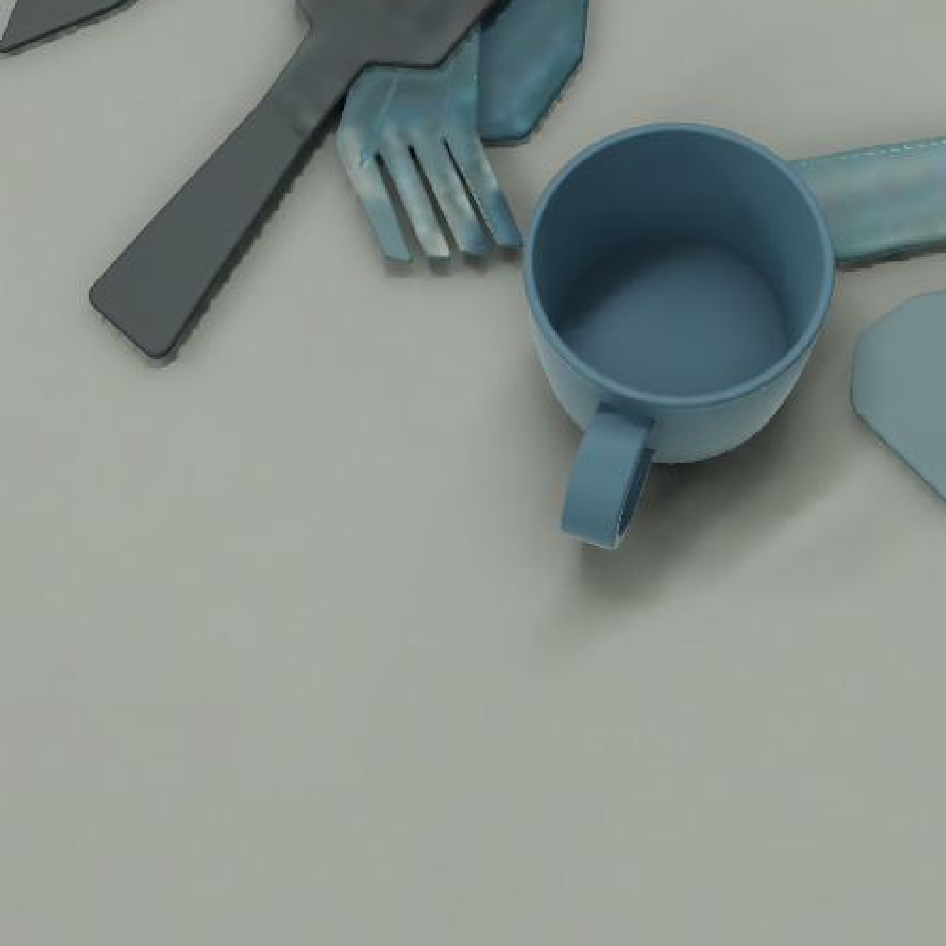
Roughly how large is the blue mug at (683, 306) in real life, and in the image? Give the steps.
Actual size ≈ 6.3 cm
Edges: (657, 122), (706, 458)
Size in pixels = √((706 - 657)² + (458 - 122)²) = 340 px
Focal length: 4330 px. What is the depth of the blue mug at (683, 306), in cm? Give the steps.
Distance from the camera = focal length × actual size / size in pixels = 4330 × 6.3 / 340 = 80.2 cm
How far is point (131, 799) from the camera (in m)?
0.78
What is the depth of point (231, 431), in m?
0.81
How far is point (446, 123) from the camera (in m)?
0.83
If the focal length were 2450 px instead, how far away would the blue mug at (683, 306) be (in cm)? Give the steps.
Distance from the camera = focal length × actual size / size in pixels = 2450 × 6.3 / 340 = 45.4 cm
